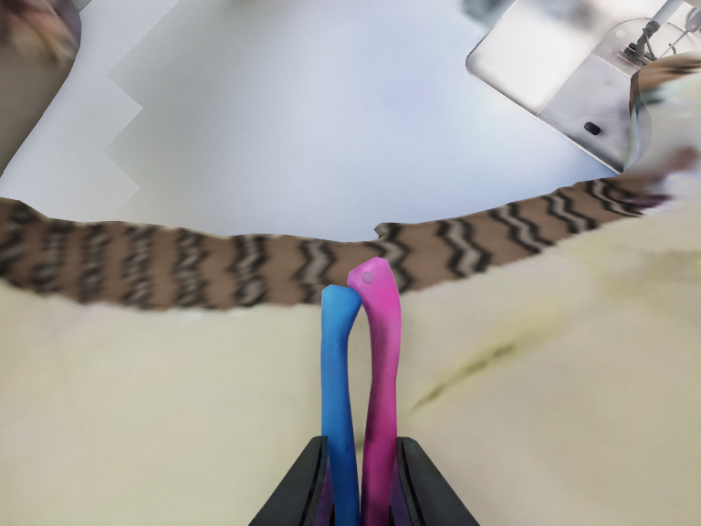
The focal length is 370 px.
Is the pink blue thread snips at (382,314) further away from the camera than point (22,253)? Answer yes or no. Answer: no
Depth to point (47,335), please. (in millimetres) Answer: 129 millimetres
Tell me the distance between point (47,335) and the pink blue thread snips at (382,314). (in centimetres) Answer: 12.1 centimetres
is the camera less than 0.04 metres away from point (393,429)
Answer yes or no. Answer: no
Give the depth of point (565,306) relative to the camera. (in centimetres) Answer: 11.5 centimetres
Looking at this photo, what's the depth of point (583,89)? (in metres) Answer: 0.226 metres
